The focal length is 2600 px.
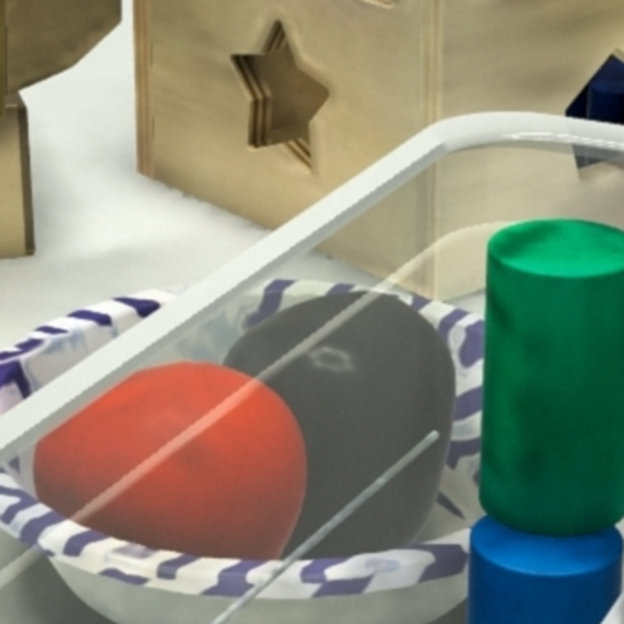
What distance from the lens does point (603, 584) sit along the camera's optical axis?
480 millimetres

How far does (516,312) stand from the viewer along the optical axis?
0.473m

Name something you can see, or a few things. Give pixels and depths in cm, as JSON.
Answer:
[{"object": "green cylinder", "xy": [543, 470], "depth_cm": 48.2}]

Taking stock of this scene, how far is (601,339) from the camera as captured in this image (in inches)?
18.62

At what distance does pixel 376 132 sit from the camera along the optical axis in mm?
732

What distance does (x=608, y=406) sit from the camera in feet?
1.573

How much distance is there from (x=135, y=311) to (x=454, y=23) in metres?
0.134

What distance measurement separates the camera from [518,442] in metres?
0.482

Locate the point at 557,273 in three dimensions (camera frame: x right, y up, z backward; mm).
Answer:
(44, 7, -467)

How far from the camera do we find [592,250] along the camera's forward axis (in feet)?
1.567

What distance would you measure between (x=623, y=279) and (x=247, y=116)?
12.54 inches

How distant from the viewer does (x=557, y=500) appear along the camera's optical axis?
1.589 feet

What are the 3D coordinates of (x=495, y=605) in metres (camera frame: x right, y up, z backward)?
(0.034, -0.054, -0.482)
